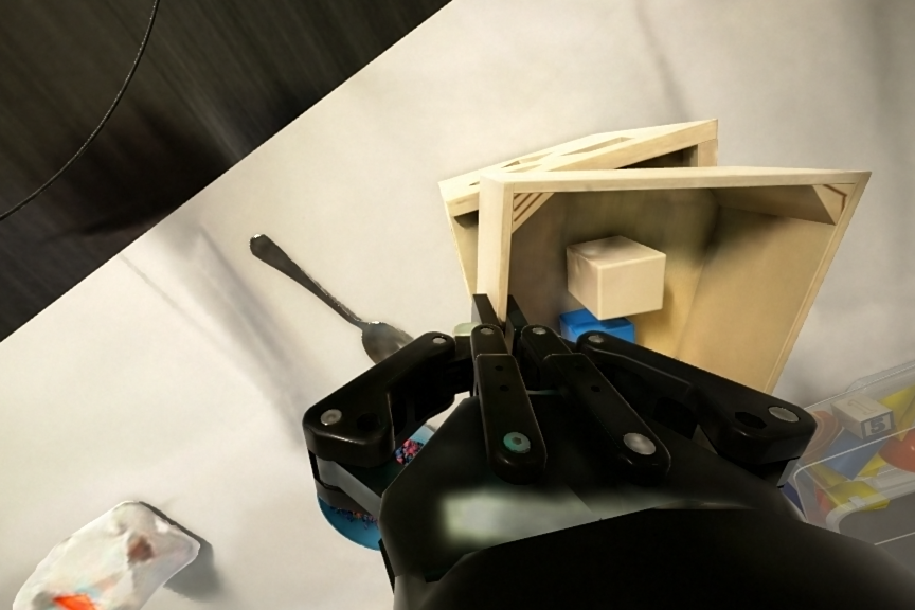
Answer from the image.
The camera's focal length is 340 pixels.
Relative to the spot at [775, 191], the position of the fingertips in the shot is lower.
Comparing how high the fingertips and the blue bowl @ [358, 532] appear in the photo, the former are higher.
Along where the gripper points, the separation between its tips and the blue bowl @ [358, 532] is 11.2 centimeters.
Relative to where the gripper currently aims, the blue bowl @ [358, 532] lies 11.5 centimeters left and 34.8 centimeters down.
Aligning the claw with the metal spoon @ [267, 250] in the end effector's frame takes 19.2 centimeters left and 1.5 centimeters down.
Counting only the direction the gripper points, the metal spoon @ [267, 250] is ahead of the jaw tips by 17.6 centimeters.
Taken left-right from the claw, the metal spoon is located 19.2 centimeters left.
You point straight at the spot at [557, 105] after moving 7.7 centimeters right and 11.1 centimeters up.
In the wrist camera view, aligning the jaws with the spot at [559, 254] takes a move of 4.2 centimeters right and 2.1 centimeters up.
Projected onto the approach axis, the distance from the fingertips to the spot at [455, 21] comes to 17.9 centimeters.
